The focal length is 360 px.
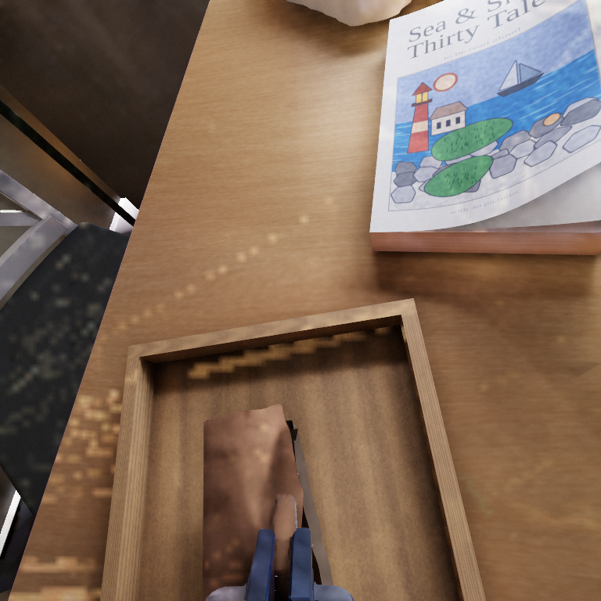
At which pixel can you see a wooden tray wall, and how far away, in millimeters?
(127,474), 188 millimeters

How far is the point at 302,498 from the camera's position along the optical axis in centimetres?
14.9

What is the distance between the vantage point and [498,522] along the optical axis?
165 mm

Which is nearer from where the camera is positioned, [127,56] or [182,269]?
[182,269]

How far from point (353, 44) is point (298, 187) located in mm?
156

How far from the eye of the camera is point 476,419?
183mm

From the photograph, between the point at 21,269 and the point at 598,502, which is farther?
the point at 21,269

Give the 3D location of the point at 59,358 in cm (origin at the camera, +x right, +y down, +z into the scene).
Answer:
(-37.7, 9.0, 56.0)

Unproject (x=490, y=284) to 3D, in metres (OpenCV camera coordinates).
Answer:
(0.110, -0.009, 0.208)

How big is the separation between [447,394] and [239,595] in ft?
0.437

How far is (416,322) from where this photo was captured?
0.184 metres

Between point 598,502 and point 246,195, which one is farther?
point 246,195

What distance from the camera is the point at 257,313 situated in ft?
0.772

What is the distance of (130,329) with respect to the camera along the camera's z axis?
0.254 metres

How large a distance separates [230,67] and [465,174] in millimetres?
262

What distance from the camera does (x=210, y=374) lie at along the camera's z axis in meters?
0.218

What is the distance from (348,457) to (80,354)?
0.519m

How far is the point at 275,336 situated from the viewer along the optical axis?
0.664 ft
